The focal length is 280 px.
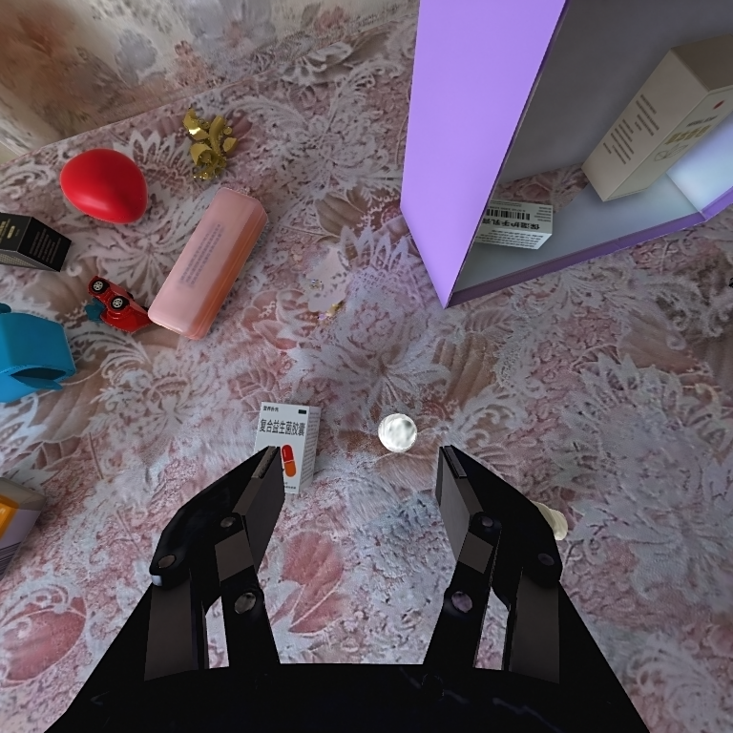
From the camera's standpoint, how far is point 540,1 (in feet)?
0.317

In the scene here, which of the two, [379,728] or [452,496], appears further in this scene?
[452,496]

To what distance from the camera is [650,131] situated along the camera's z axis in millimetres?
240

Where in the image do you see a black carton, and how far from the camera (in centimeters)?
(17, 248), 25.8 centimeters

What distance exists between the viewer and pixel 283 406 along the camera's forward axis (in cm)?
22.3

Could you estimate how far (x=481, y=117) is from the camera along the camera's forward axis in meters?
0.143

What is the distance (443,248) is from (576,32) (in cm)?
16.8

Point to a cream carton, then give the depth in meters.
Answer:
(620,171), 0.270 meters

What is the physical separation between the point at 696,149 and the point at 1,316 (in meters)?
0.669

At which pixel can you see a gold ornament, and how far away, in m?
(206, 156), 0.299 m

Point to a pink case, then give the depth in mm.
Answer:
[239,228], 265 mm

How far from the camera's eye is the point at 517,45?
4.35 inches

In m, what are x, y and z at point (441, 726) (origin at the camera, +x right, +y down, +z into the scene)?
(0.010, 0.047, 0.036)

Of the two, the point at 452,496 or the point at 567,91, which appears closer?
the point at 452,496

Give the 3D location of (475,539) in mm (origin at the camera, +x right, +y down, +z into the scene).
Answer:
(31, 49, 78)

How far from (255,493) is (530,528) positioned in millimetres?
87

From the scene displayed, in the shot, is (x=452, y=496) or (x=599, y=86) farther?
(x=599, y=86)

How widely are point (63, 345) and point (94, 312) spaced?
44 mm

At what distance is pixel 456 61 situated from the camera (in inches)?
5.86

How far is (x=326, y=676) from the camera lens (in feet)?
0.135

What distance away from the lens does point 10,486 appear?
24.6cm
